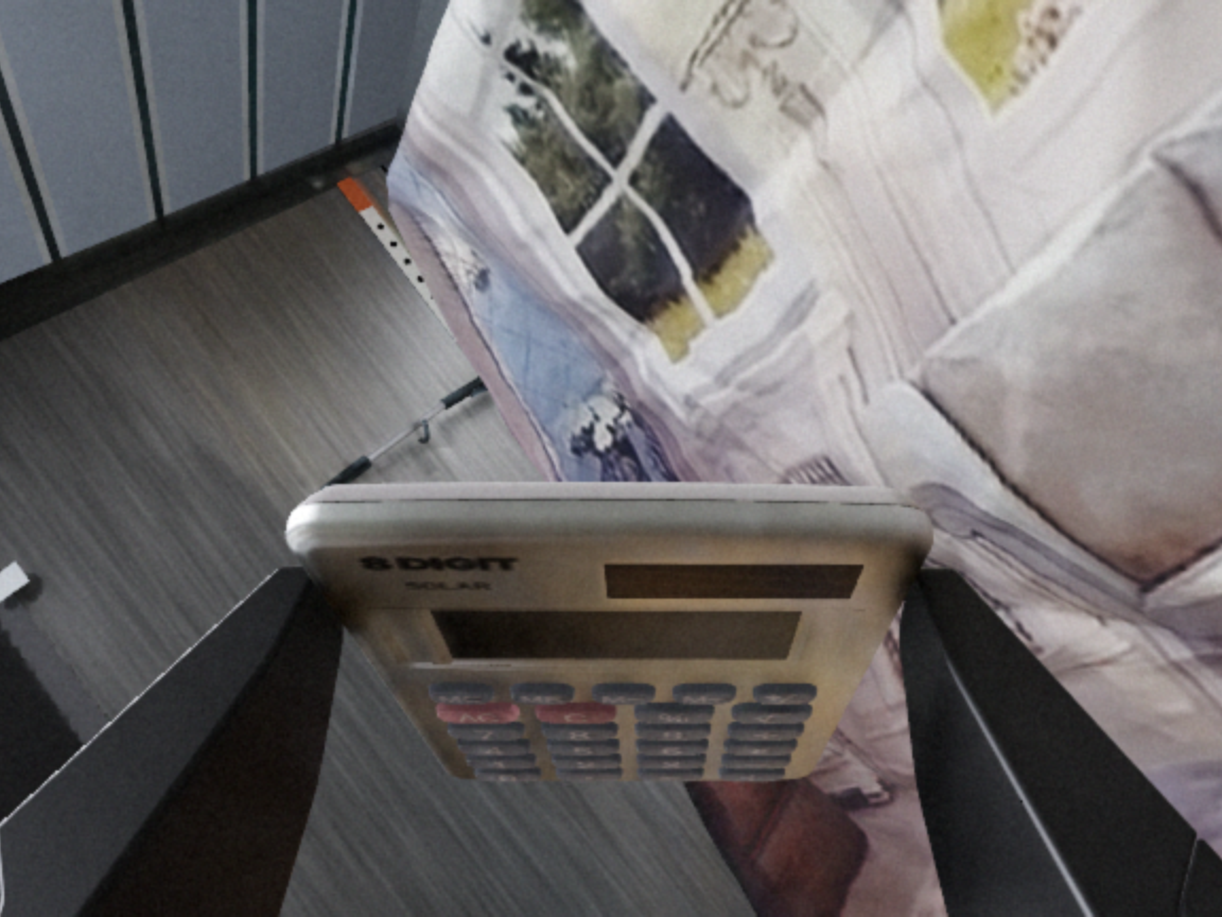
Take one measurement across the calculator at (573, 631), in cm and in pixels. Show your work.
Real span ≈ 5.5 cm
Endpoints: (347, 631), (886, 631)
Apparent span = 886 - 347 = 539 px
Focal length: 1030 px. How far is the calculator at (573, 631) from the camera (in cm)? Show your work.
Distance = focal length · real span / apparent span = 1030 · 5.5 / 539 = 10.5 cm
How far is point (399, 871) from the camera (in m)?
1.808
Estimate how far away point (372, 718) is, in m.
1.879
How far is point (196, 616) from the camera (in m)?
1.837
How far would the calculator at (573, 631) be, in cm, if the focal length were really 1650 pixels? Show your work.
Distance = focal length · real span / apparent span = 1650 · 5.5 / 539 = 16.8 cm
